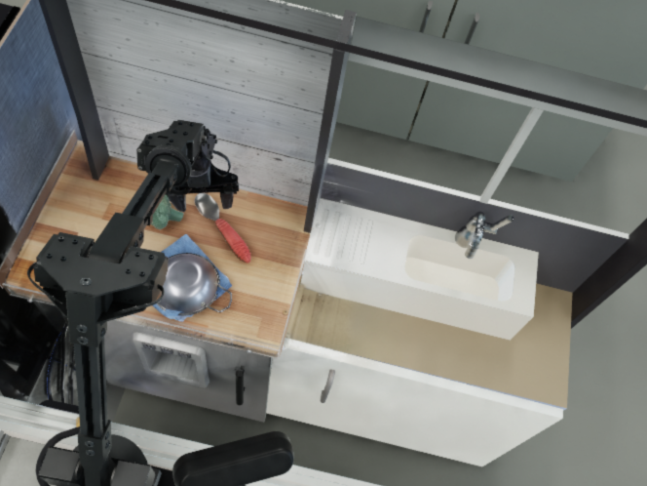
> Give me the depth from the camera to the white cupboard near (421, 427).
From where the picture was taken, the white cupboard near (421, 427) is about 125.6 cm away.
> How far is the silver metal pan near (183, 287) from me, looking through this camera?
The distance between the lens and the silver metal pan near (183, 287) is 95.0 cm.
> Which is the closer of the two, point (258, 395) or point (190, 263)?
Of point (258, 395) and point (190, 263), the lower depth value goes to point (190, 263).
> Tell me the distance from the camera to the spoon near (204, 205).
The depth of the spoon near (204, 205) is 105.5 cm.
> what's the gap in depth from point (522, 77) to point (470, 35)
The distance from the camera to point (470, 35) exceeds that to point (522, 77) by 63.1 cm.
